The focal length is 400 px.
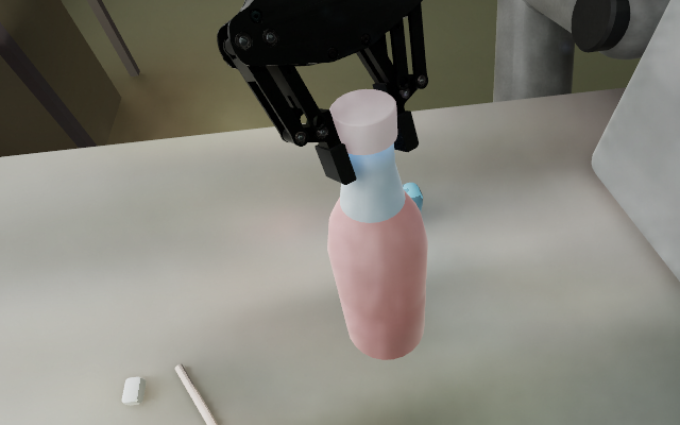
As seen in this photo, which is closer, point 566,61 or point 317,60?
point 317,60

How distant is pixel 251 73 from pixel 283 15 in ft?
0.079

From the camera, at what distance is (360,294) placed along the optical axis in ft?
0.772

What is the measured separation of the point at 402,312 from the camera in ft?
0.821

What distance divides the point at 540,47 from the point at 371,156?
2.803 ft

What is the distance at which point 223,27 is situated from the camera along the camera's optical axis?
0.158 meters

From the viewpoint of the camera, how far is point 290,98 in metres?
0.170

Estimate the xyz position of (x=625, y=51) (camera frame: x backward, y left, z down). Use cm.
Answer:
(-61.3, -44.2, -25.0)

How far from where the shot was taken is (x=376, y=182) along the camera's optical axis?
0.626ft

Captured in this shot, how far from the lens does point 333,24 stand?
155mm

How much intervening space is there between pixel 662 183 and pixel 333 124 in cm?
41.6

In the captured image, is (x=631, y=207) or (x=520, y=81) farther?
(x=520, y=81)

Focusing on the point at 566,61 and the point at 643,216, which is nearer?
the point at 643,216

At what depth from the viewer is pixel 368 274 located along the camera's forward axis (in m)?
0.220

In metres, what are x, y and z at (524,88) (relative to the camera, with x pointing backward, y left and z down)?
(-0.888, -0.414, -0.278)

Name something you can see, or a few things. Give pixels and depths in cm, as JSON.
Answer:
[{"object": "small white block", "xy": [135, 384], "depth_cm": 39.2}, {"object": "pink drink bottle", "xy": [384, 272], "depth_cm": 21.8}, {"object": "thin white rod", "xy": [202, 405], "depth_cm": 38.4}]

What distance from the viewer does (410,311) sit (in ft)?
0.845

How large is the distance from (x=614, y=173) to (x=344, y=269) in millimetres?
422
